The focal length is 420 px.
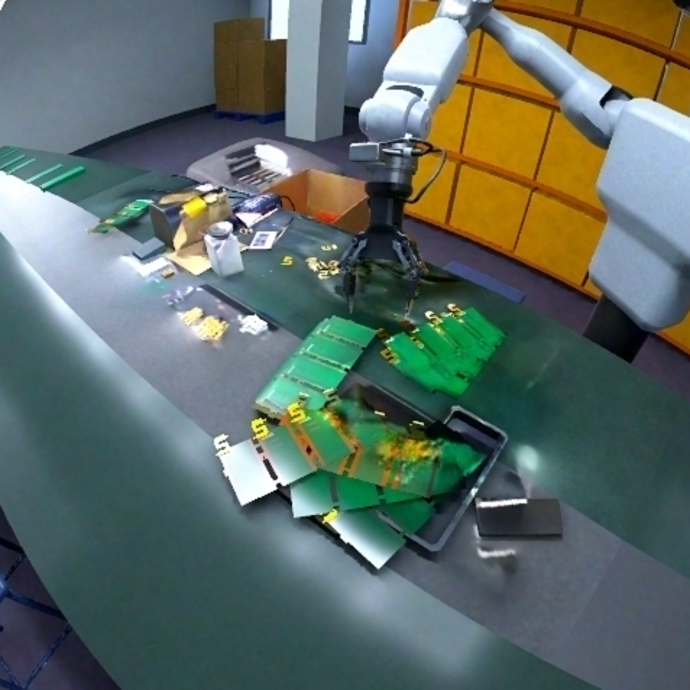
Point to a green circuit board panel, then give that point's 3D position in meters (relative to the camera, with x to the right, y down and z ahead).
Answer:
(359, 336), at (0.022, -0.013, 0.640)

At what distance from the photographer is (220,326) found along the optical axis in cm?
67.1

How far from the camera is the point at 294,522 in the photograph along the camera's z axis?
1.416ft

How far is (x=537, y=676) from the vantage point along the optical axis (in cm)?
29.1

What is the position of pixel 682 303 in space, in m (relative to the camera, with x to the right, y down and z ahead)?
(0.577, -0.099, 0.558)

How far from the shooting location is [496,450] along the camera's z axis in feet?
1.585

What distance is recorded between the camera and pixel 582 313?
2015 mm

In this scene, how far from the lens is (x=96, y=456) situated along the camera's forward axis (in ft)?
1.600

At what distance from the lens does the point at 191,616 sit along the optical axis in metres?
0.346

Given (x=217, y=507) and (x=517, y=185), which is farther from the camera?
(x=517, y=185)

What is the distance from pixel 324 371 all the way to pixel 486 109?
6.437ft

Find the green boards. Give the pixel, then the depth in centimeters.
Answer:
(313, 488), 44.2 centimeters

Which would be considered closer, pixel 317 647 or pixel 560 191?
pixel 317 647

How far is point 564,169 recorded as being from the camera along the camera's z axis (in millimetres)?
1771

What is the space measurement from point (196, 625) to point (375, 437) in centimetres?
29.8

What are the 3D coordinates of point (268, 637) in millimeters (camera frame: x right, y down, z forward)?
(-84, 282, 335)

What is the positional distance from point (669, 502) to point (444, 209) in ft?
7.218

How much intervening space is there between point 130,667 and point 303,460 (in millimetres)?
309

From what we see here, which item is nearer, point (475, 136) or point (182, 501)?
point (182, 501)
